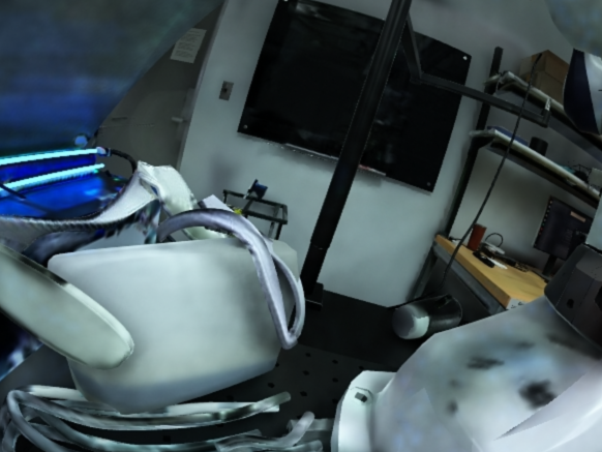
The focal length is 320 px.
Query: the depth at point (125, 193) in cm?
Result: roughly 24 cm
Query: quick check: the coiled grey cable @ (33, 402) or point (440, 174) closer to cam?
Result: the coiled grey cable @ (33, 402)
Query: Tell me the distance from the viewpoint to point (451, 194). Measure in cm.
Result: roughly 181 cm
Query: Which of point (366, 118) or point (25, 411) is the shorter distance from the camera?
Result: point (25, 411)
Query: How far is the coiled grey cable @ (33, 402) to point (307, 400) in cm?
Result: roughly 18 cm
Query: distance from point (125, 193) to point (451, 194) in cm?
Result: roughly 192 cm
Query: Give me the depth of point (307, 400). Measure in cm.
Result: roughly 21 cm
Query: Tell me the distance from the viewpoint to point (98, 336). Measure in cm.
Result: roughly 10 cm
